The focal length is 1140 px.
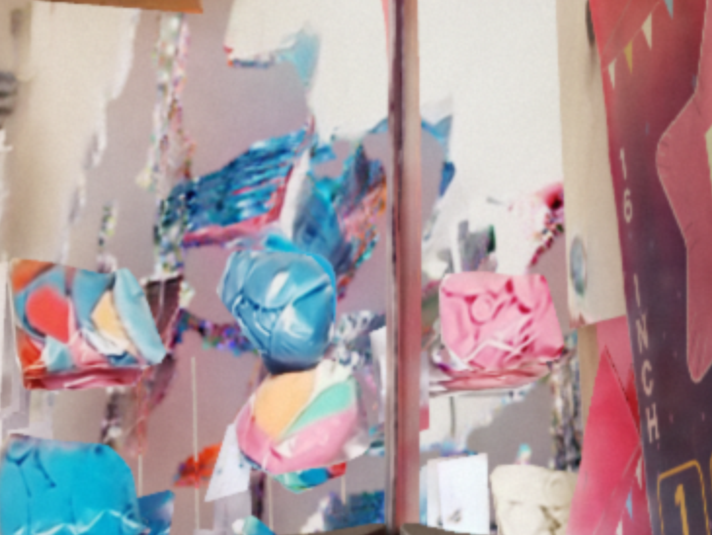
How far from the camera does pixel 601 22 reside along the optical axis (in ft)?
1.230

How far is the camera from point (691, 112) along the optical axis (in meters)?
0.290

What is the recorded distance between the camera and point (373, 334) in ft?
2.602

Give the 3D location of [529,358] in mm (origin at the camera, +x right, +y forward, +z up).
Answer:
(121, 787, -63)

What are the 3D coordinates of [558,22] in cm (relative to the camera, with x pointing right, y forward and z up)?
(9.7, 54.6, 11.6)

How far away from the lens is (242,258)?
0.780m

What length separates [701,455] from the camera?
0.288m

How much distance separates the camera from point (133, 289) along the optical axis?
0.685 m

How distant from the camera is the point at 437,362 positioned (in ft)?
2.817

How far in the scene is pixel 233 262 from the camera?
78.1 centimetres

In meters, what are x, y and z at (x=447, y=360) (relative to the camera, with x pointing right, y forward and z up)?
(0.069, 0.852, -0.070)

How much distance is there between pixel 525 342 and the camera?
0.785m
